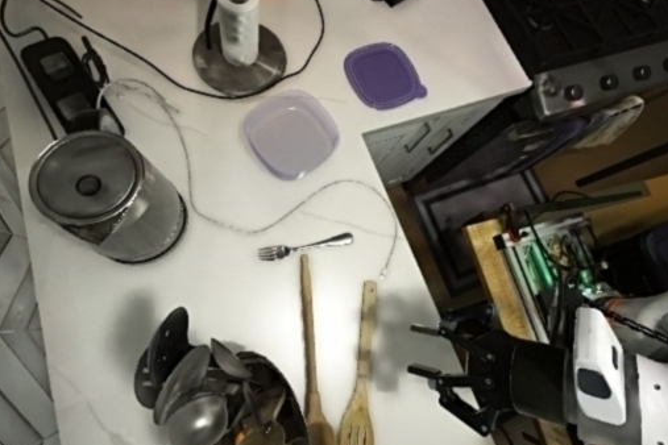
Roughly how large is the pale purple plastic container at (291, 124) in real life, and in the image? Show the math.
True size: about 17.3 cm
Endpoints: (268, 98), (315, 168)
Size in the image = sqrt((315 - 268)^2 + (168 - 98)^2) = 84 px
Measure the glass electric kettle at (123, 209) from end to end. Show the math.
True size: about 22.5 cm
Endpoints: (54, 140), (163, 250)
Size in the image = sqrt((163 - 54)^2 + (250 - 140)^2) = 155 px
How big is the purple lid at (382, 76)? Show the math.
True size: about 17.2 cm
Endpoints: (364, 46), (399, 106)
Size in the image = sqrt((399 - 364)^2 + (106 - 46)^2) = 69 px
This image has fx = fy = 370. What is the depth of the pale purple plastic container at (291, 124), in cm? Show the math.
Depth = focal length * true size / size in the image = 370 * 17.3 / 84 = 76.2 cm
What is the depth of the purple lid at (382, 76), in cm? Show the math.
Depth = focal length * true size / size in the image = 370 * 17.2 / 69 = 92.2 cm
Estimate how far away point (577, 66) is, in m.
1.02
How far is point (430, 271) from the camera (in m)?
1.70
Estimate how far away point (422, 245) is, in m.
1.74
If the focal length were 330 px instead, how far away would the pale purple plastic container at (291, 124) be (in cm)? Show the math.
Depth = focal length * true size / size in the image = 330 * 17.3 / 84 = 68.0 cm
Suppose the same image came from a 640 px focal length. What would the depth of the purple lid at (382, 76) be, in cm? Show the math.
Depth = focal length * true size / size in the image = 640 * 17.2 / 69 = 159.5 cm
